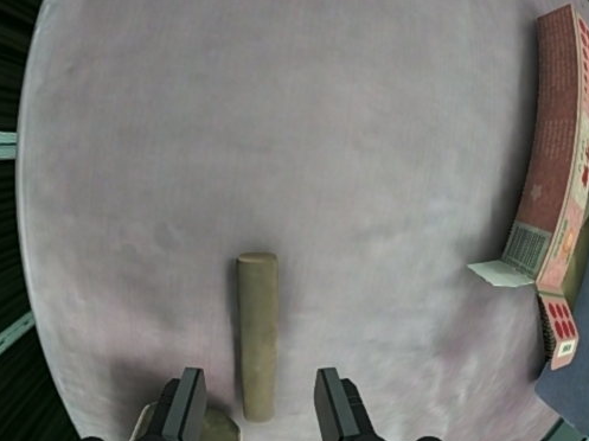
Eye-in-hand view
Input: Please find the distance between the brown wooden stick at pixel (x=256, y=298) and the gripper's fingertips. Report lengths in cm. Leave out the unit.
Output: 4.0
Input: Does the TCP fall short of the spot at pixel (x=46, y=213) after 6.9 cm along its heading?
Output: No
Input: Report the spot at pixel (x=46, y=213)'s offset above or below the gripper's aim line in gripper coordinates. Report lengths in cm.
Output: 6.7 up
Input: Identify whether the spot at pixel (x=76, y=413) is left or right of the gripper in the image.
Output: left
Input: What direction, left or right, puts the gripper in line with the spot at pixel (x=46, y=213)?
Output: left
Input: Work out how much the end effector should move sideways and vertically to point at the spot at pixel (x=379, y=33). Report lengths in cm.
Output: 5.5 to the right / 15.1 up
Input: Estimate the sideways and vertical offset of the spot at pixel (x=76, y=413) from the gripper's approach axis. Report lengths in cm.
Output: 14.4 to the left / 9.2 down
